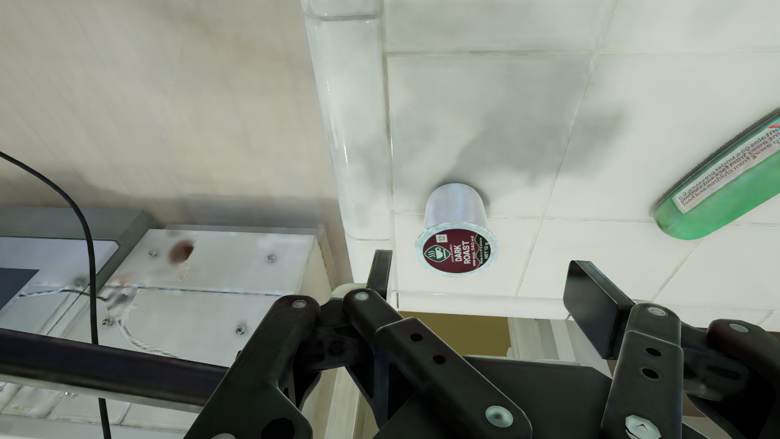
Prompt: If the gripper were to line up with the green handled gas lighter, would it shift left or right?
Response: right

Prompt: What vertical jog, in the gripper frame, puts the fingertips in line with point (751, 129) in centimeters? A rough figure will do. Write numbers in words.
Response: up six centimetres

Prompt: How much do the fingers need to go left or right to get in line with point (751, 129) in centimeters? A rough figure will do. Write numbers in words.
Response: right fifteen centimetres

Prompt: Is the gripper currently to the right of point (681, 82), so that it must move left?
Response: no

Prompt: Are the gripper and point (371, 196) aligned to within 2 centimetres?
Response: no

